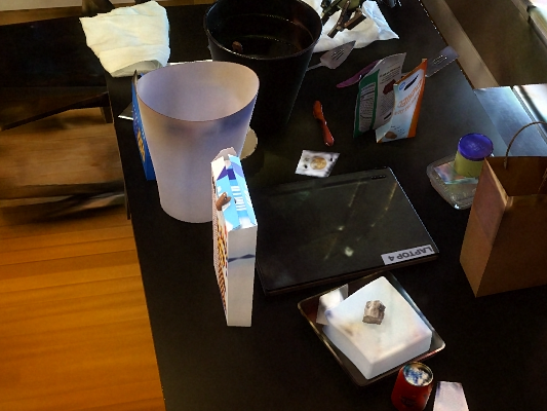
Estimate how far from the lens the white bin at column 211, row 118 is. 2.18 meters
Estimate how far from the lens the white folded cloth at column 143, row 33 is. 2.64 meters
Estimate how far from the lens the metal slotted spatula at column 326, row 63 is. 2.65 meters
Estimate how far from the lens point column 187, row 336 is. 1.95 meters
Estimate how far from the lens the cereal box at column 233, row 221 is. 1.77 meters
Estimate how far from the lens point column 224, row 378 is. 1.89 meters
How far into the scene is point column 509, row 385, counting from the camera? 1.92 meters
